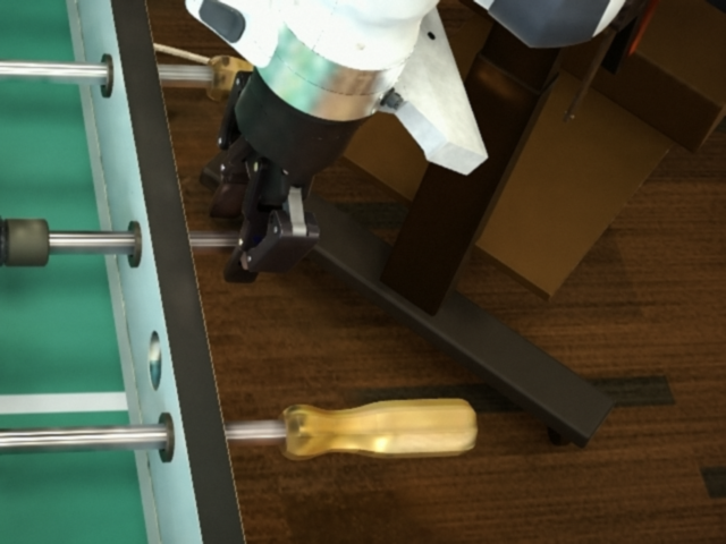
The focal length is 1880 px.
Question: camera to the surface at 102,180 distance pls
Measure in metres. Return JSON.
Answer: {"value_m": 1.34}

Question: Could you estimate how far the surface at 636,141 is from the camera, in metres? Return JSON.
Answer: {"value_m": 2.32}

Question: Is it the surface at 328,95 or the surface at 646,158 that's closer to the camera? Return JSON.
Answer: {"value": "surface at 328,95"}

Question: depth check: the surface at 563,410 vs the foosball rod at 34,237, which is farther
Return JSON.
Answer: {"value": "surface at 563,410"}

